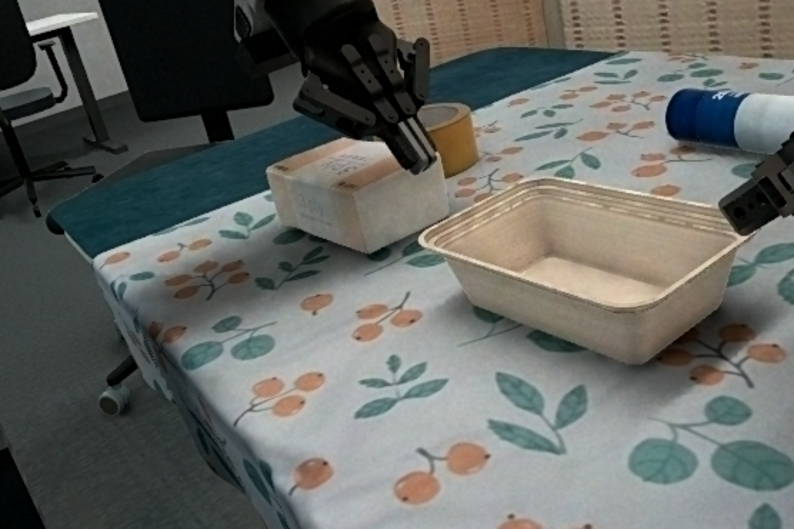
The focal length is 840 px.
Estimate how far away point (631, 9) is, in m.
1.193
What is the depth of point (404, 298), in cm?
58.9
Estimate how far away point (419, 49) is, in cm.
66.5
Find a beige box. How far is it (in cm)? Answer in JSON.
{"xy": [607, 283], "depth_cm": 54.0}
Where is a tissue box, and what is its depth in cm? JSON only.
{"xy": [380, 206], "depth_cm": 66.3}
